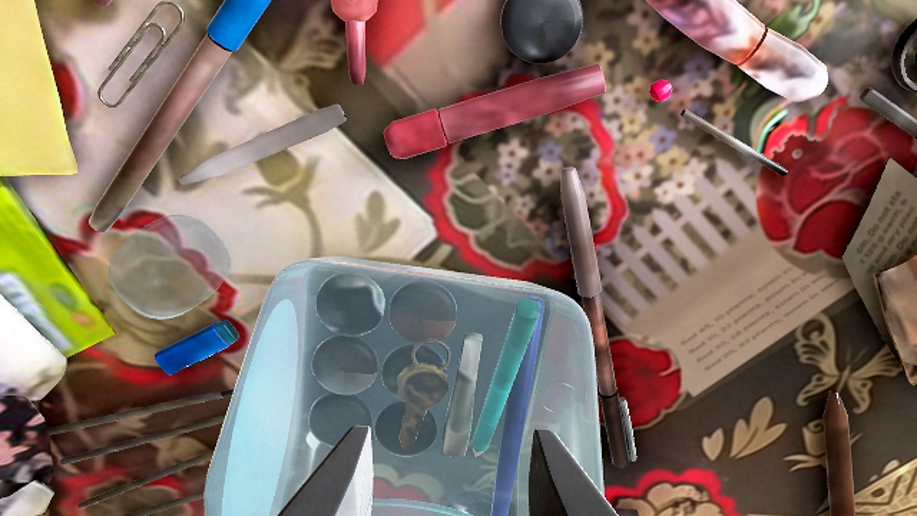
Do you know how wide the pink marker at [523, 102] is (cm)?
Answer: Around 1.2 cm, I'd say.
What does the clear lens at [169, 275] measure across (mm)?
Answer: My estimate is 35 mm.
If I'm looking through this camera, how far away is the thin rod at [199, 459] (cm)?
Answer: Its depth is about 29.2 cm.
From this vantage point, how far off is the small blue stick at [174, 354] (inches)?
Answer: Depth: 10.5 in.
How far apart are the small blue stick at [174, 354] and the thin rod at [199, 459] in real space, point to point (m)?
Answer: 0.057 m or so.
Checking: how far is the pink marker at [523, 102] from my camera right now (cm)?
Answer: The depth is 21.9 cm.
